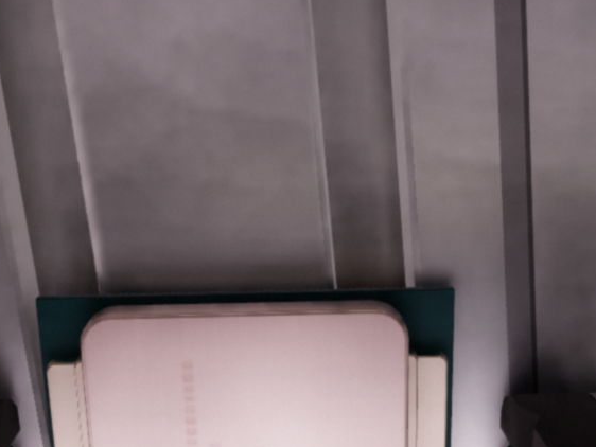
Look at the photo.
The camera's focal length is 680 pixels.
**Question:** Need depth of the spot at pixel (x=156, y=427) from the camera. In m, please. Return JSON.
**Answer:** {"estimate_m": 0.085}

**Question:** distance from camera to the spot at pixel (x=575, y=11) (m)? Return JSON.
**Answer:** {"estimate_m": 0.079}

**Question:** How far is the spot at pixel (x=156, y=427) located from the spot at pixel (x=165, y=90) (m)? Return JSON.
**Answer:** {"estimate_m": 0.042}

